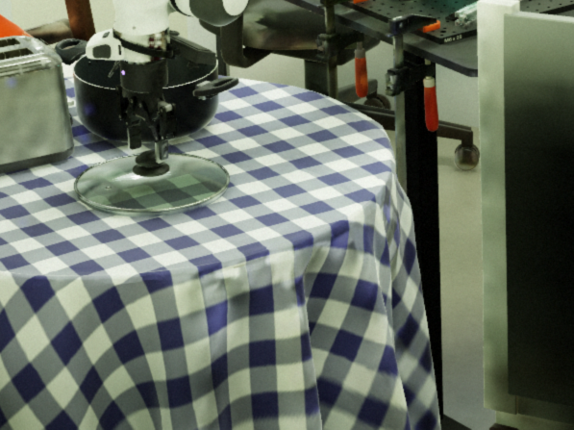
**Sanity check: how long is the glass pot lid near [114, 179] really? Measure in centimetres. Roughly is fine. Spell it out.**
Twenty-five centimetres.

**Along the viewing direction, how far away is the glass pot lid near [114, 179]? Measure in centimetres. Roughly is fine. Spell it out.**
Four hundred forty-seven centimetres.

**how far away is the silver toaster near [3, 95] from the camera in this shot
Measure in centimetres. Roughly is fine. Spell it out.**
Four hundred fifty-four centimetres.

